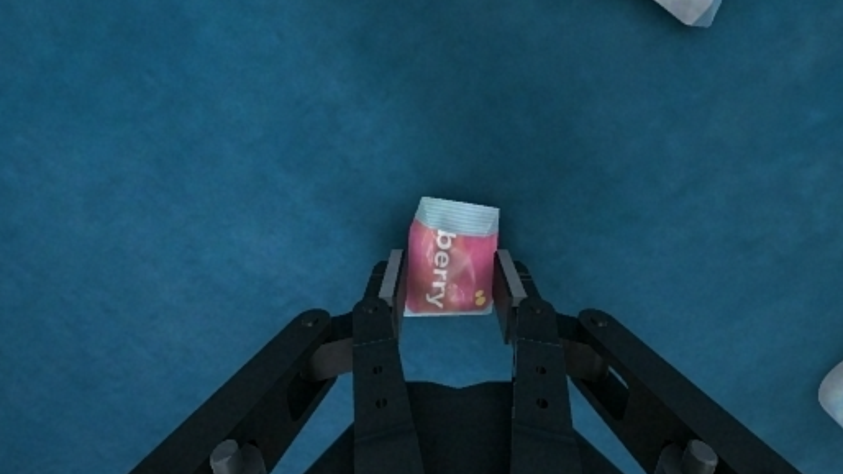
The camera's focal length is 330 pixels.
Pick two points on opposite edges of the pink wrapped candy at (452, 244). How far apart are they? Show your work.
Actual size: about 5.3 cm
Edge pixels: (448, 314), (455, 201)
Size in pixels = sqrt((455 - 448)^2 + (314 - 201)^2) = 113 px
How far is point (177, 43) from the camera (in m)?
0.134
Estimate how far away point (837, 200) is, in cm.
15.5
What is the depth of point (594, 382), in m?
0.105
